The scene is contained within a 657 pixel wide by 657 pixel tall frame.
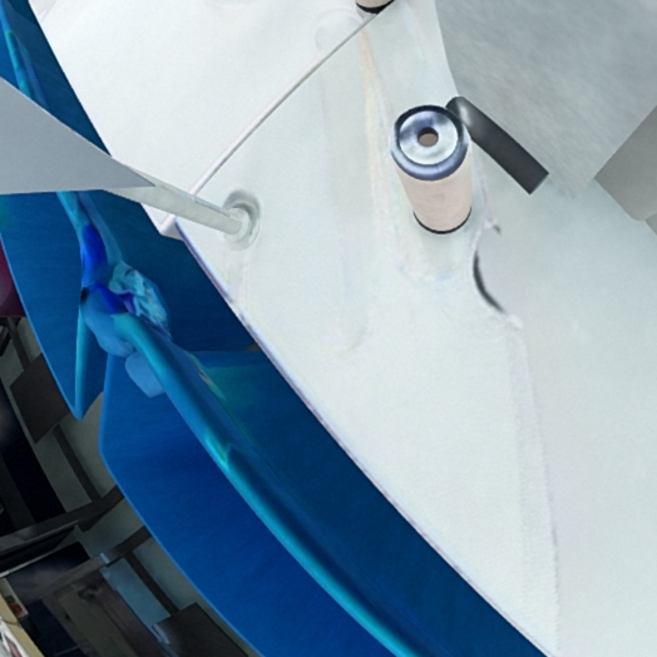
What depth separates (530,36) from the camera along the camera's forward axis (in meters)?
0.11

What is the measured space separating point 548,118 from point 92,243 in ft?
1.26

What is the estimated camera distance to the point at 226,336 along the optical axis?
2.963ft

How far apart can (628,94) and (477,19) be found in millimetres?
71

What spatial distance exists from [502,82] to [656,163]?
0.09 metres

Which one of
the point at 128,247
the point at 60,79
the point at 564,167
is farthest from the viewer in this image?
the point at 60,79

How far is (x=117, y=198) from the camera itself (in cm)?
51.3

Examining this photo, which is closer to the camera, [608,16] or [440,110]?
[608,16]

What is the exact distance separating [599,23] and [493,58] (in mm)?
78

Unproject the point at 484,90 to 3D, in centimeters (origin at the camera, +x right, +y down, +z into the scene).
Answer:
(8.5, -12.6, 18.4)

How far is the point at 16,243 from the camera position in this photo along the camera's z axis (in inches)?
27.53

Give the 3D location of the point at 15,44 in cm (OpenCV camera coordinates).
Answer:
(-55.6, -46.6, 44.1)

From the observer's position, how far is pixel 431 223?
23.2cm

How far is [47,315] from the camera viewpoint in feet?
2.19

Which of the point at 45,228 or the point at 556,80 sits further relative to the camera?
the point at 45,228

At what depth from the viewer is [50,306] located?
68.6cm

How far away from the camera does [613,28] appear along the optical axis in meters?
0.07

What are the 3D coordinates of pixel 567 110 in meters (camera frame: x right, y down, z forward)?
(0.101, -0.088, 0.135)

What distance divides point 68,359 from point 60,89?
0.52 m

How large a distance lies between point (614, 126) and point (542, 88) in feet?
0.12

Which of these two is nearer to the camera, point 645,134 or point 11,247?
point 645,134

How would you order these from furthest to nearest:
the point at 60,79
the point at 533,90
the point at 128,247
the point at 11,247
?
the point at 11,247, the point at 60,79, the point at 128,247, the point at 533,90

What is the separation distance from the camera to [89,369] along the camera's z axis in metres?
0.49
